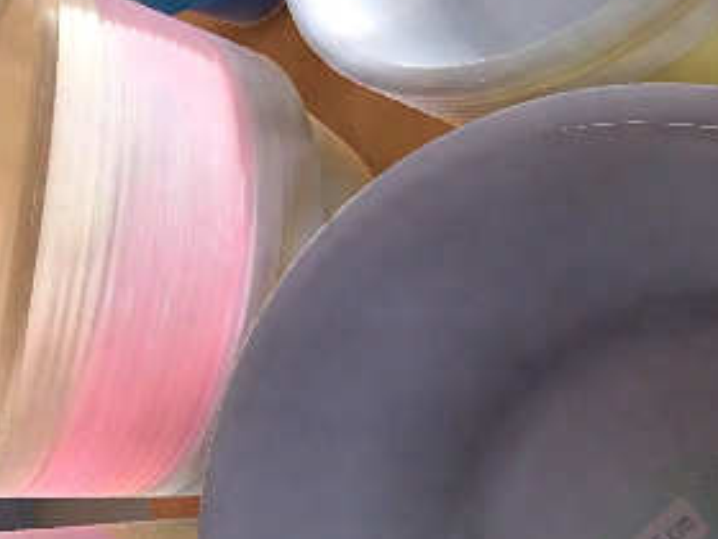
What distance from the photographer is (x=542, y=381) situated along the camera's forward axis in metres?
0.341

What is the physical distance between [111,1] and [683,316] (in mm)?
403

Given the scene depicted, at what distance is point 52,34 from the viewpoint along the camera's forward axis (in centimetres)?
41.2

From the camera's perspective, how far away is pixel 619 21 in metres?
0.288

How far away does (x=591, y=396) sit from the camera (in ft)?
1.070

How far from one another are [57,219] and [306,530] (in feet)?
0.672

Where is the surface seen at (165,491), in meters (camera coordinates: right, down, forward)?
(-0.148, 0.159, 0.555)

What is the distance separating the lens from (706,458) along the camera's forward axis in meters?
0.284

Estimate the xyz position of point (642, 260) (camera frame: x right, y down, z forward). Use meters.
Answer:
(0.103, -0.005, 0.272)

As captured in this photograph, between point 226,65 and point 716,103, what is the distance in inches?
15.71

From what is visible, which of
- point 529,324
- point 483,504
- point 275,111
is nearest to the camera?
point 529,324

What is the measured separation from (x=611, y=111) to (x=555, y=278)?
0.108 meters

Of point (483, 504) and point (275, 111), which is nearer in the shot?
point (483, 504)

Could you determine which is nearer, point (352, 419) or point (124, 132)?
point (352, 419)

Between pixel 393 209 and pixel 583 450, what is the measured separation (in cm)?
15.1

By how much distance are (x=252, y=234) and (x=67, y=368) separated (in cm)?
13.7

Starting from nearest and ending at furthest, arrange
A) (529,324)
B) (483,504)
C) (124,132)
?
(529,324)
(483,504)
(124,132)

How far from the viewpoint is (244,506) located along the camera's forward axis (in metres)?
0.312

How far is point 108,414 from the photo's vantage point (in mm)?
447

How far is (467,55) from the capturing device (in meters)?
0.462

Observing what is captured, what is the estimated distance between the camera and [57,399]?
0.419 m

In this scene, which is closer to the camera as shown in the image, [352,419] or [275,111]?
[352,419]

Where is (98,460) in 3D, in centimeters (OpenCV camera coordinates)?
(-16.9, 11.4, 47.0)
